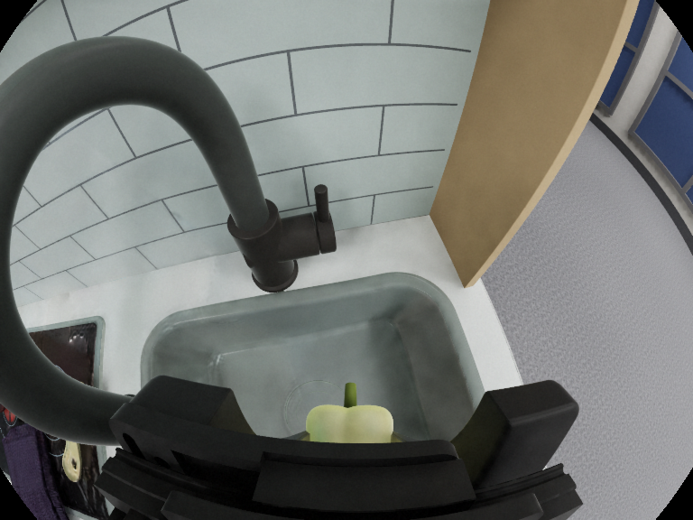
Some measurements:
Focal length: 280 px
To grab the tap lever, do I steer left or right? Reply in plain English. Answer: Relative to the gripper, the tap lever is on the left.
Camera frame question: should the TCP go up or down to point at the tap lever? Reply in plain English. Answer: In the camera picture, the jaws need to travel toward the tap lever by going up.
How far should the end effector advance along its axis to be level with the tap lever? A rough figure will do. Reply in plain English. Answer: The along-axis distance from the fingertips to the tap lever works out to 6 cm.
